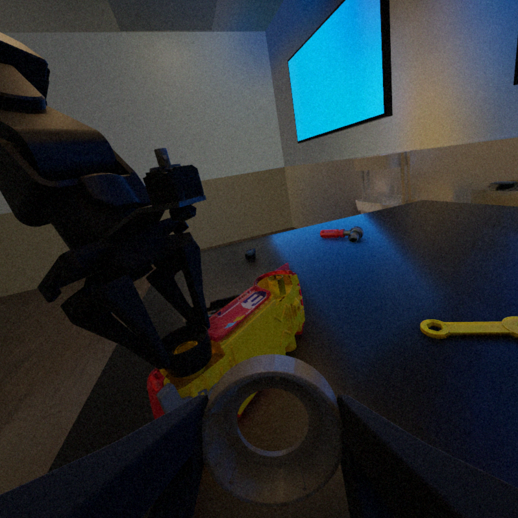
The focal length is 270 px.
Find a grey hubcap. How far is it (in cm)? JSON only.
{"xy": [263, 468], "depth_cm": 7.7}
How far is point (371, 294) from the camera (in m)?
0.473
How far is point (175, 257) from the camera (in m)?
0.233
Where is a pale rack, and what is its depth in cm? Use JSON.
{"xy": [384, 164], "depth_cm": 163.2}
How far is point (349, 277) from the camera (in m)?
0.550
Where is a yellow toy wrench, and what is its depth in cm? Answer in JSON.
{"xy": [500, 327], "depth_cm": 33.7}
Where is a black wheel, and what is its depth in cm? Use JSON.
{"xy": [180, 361], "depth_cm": 20.7}
